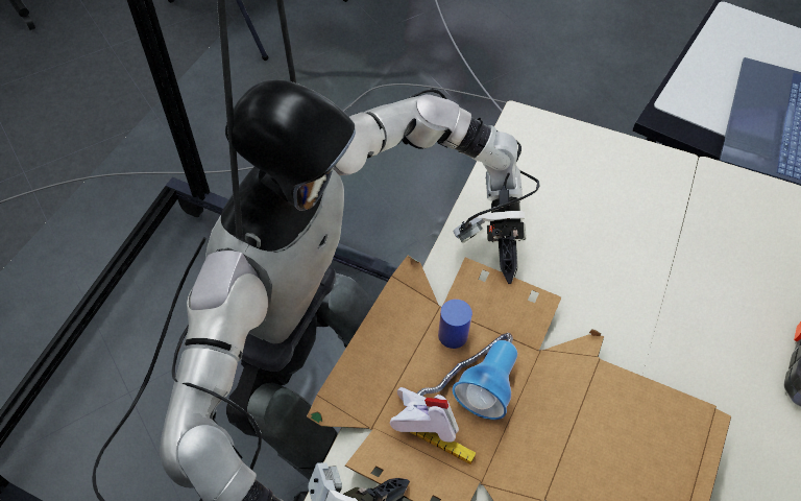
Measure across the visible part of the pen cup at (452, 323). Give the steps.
Actual span ≈ 4.9 cm
Opposite edges: (439, 321), (470, 326)
Apparent span = sqrt((470 - 439)^2 + (326 - 321)^2) = 31 px
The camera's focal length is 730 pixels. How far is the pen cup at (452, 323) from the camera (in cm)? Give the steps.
Depth = focal length * actual span / apparent span = 730 * 4.9 / 31 = 115.4 cm
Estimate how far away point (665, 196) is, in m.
1.405
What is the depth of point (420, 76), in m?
2.755
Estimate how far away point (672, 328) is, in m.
1.232
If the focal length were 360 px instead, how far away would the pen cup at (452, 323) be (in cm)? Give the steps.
Depth = focal length * actual span / apparent span = 360 * 4.9 / 31 = 56.9 cm
